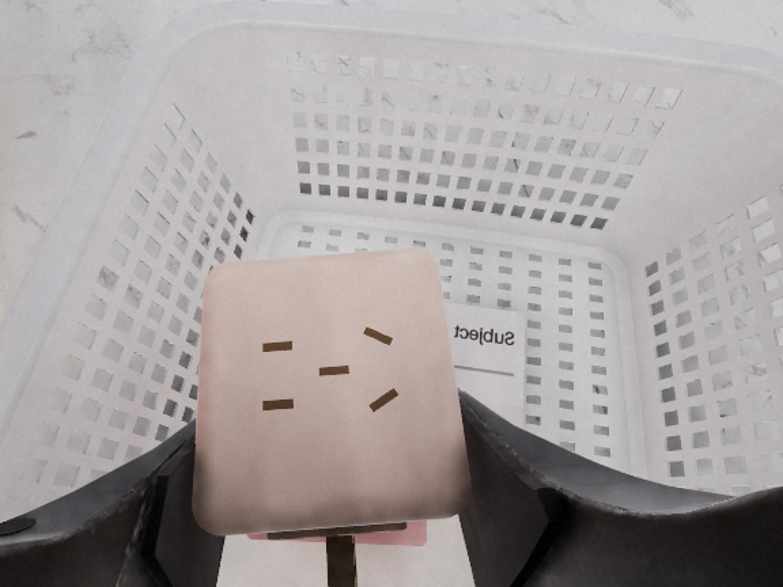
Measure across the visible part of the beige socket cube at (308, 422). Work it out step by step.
Actual size ≈ 5.5 cm
Opposite edges: (196, 431), (460, 411)
Size in pixels = √((460 - 196)² + (431 - 411)²) = 265 px
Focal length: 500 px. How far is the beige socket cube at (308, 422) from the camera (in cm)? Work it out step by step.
Distance from the camera = focal length · actual size / size in pixels = 500 · 5.5 / 265 = 10.4 cm
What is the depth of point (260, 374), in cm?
10.8
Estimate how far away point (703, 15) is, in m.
0.353
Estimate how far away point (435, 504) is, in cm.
9.8
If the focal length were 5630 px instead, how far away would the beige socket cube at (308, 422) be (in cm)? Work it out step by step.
Distance from the camera = focal length · actual size / size in pixels = 5630 · 5.5 / 265 = 116.8 cm
